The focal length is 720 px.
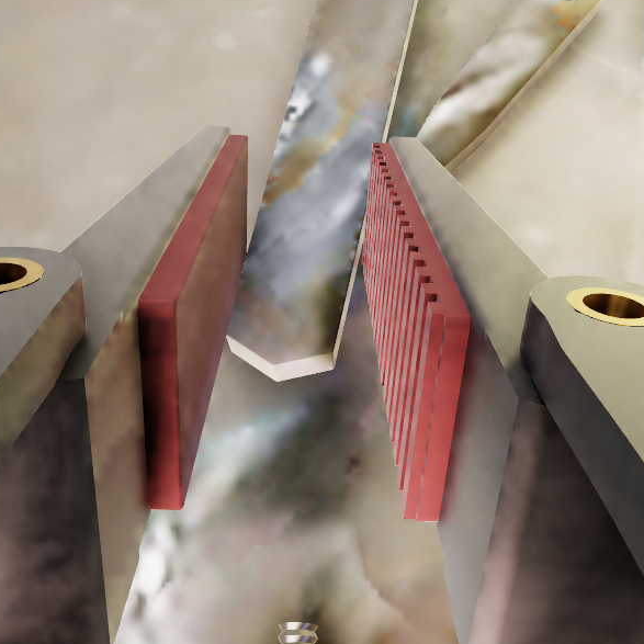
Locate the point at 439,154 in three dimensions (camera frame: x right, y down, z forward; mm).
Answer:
(24, -34, 144)

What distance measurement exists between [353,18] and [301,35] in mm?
24

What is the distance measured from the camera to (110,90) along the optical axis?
0.534 feet

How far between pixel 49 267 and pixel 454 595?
0.040 metres

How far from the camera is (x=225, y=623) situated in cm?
11.2

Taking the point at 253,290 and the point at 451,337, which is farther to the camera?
the point at 253,290

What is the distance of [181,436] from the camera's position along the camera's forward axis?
0.206ft

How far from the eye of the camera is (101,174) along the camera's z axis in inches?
5.99

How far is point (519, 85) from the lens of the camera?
152 millimetres

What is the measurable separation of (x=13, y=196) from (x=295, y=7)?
0.261 feet

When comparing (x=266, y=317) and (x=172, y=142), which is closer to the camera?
(x=266, y=317)

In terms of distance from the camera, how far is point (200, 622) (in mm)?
112

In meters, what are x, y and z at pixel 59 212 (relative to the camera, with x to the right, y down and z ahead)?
(-0.054, -0.023, 0.148)

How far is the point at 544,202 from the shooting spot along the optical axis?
14.5 cm

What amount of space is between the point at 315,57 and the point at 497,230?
83 mm

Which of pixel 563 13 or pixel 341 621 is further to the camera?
pixel 563 13

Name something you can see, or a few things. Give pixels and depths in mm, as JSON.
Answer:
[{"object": "small spanner", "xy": [539, 12], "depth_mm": 161}]

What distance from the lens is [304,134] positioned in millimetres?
135
